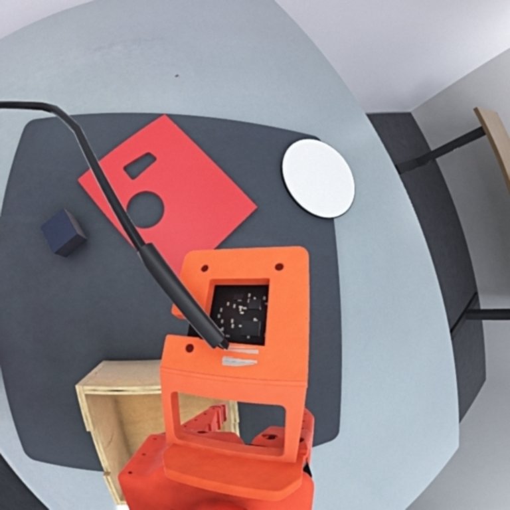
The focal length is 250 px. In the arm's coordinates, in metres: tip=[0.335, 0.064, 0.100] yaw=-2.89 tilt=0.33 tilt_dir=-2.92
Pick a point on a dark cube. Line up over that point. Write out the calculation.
Dark cube: at (64, 234)
Where the gripper would land: (232, 387)
Error right in the picture ≈ -0.145 m
Error up in the picture ≈ 0.121 m
Picture right, in the arm's axes = (cos(yaw), sin(yaw)) = (cos(-2.89), sin(-2.89)) = (-0.969, -0.249)
Picture up, in the arm's axes = (-sin(yaw), cos(yaw)) = (0.249, -0.969)
Move = error right × picture right + error up × picture up = -0.145 × (-0.969, -0.249) + 0.121 × (0.249, -0.969) = (0.171, -0.081) m
Goal = tip + move = (0.335, 0.064) + (0.171, -0.081) = (0.506, -0.017) m
Distance to move = √(0.171² + (-0.081)²) = 0.189 m
Lined up before moving (within 0.02 m)? 0.189 ≥ 0.02, so no
